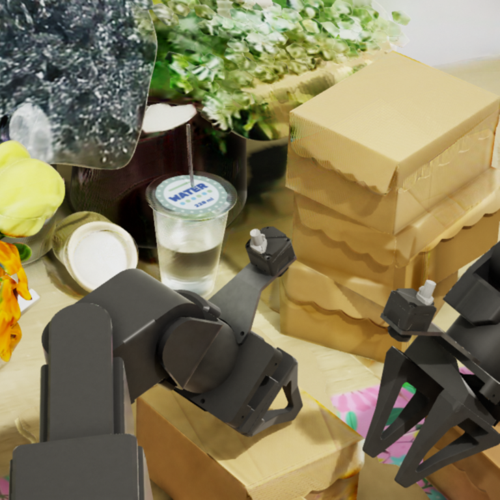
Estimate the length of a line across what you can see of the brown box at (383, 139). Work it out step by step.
True span ≈ 16.1 cm
Edge pixels: (301, 104), (474, 179)
Span in pixels = √((474 - 301)² + (179 - 104)²) = 189 px
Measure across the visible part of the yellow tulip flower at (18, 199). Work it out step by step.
True span ≈ 6.9 cm
Edge pixels: (12, 237), (27, 150)
Span in pixels = √((27 - 12)² + (237 - 150)²) = 88 px
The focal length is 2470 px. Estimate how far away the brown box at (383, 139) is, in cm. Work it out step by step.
Depth = focal length · true span / span in pixels = 2470 · 16.1 / 189 = 210.4 cm
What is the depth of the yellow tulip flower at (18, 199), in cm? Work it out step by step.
Depth = focal length · true span / span in pixels = 2470 · 6.9 / 88 = 193.7 cm
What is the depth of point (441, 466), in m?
1.770
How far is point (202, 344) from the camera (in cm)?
173.5
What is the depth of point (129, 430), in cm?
165.9
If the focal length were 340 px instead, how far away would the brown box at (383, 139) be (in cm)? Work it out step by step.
Depth = focal length · true span / span in pixels = 340 · 16.1 / 189 = 29.0 cm
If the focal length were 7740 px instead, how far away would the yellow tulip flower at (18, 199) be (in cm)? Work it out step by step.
Depth = focal length · true span / span in pixels = 7740 · 6.9 / 88 = 606.9 cm
